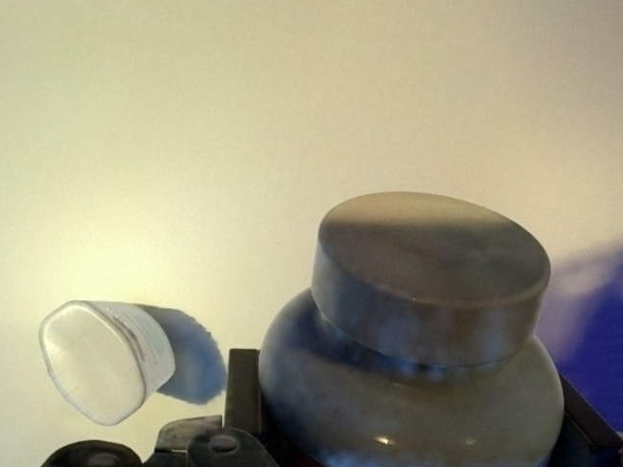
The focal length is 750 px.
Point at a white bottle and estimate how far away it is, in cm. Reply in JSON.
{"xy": [164, 359], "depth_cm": 34.4}
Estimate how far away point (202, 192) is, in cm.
39.7
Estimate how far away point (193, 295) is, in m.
0.39
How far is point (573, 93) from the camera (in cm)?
40.3
